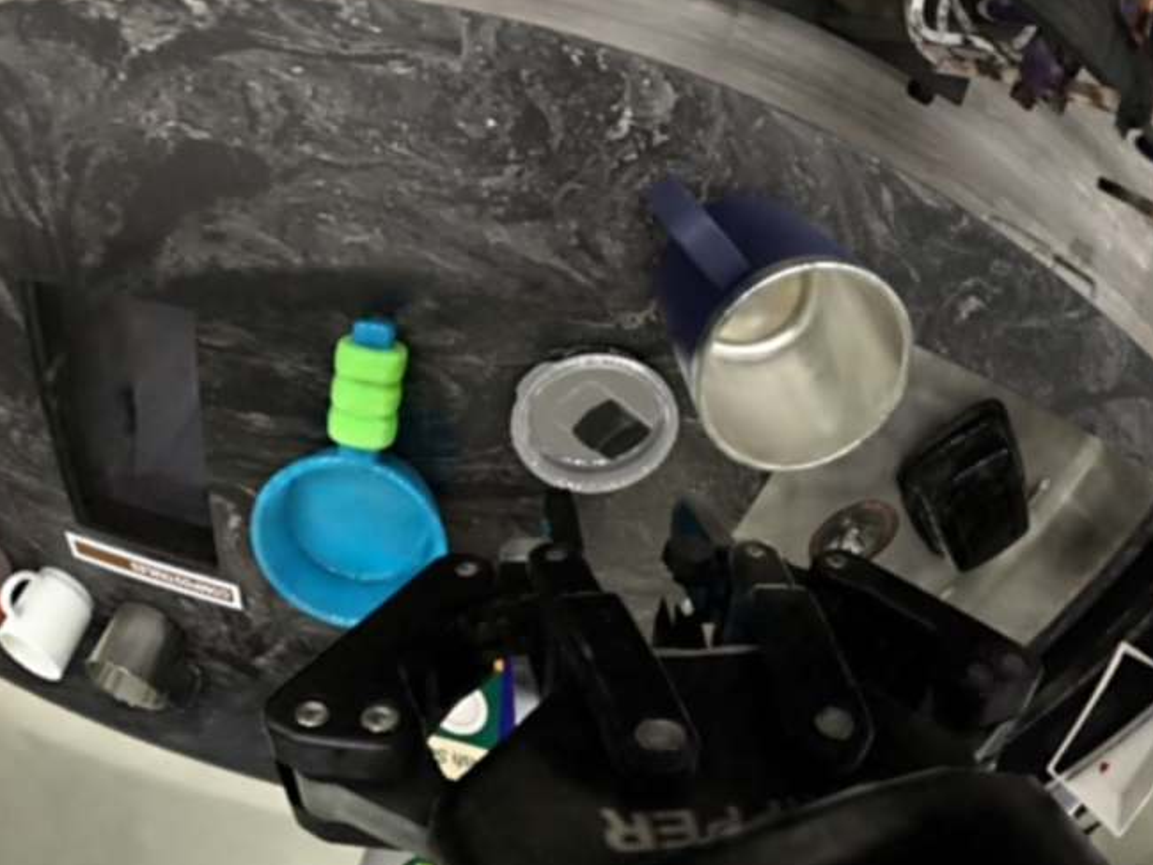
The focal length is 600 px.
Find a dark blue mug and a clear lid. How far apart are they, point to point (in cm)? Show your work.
Dark blue mug: at (765, 397), depth ~ 25.9 cm
Clear lid: at (605, 408), depth ~ 32.0 cm
Difference across the image ~ 6.6 cm
Depth difference = 32.0 - 25.9 = 6.1 cm
Distance = sqrt(difference across the image**2 + depth difference**2) = sqrt(6.6**2 + 6.1**2) = 9.0 cm
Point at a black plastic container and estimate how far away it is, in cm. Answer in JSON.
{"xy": [985, 483], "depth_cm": 46.3}
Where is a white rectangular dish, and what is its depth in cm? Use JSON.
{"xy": [1075, 786], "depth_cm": 37.1}
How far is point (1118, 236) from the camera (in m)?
0.907
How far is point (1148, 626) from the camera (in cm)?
34.9
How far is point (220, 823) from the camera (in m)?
0.443
